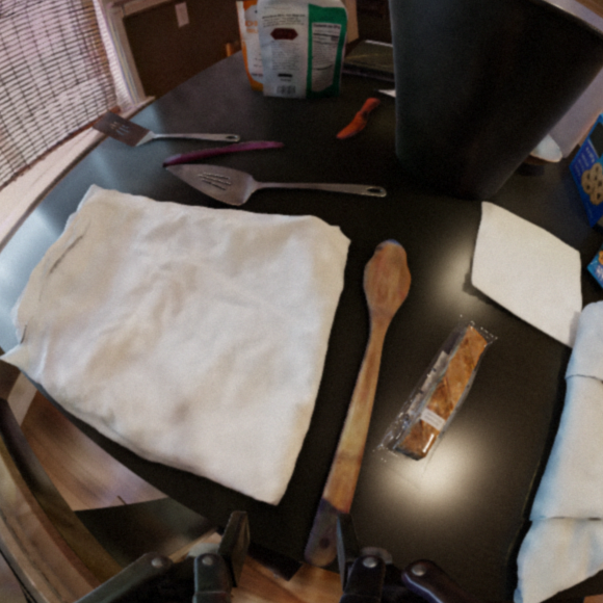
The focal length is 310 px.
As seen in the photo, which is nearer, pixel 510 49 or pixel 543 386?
pixel 510 49

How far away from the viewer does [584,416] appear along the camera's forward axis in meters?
0.199

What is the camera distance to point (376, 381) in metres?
0.244

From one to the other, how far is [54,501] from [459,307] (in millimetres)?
498

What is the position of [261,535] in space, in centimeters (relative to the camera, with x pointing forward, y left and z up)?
(19.2, 3.1, -17.8)

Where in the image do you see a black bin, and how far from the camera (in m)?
(518, 58), 0.160 m

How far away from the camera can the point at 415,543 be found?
18.4 centimetres

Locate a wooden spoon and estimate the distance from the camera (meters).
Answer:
(385,266), 0.300 meters

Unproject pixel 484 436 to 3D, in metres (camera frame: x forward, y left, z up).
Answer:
(0.223, -0.159, -0.117)

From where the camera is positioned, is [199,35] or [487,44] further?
[199,35]

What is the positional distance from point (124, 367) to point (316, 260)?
7.65 inches

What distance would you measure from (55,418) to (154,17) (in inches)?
65.30

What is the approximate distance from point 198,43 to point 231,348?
160.5 centimetres

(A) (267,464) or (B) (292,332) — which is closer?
(A) (267,464)

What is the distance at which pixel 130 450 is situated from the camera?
0.221m

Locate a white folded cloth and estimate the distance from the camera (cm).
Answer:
(213,303), 28.0 cm

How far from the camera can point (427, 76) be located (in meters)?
0.237

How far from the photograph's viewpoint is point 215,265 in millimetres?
289

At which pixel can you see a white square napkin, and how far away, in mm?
(515, 276), 298 mm

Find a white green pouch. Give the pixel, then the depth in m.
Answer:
[303,54], 0.411 m

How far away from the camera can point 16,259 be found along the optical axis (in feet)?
1.084

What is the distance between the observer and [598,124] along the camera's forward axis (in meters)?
0.319
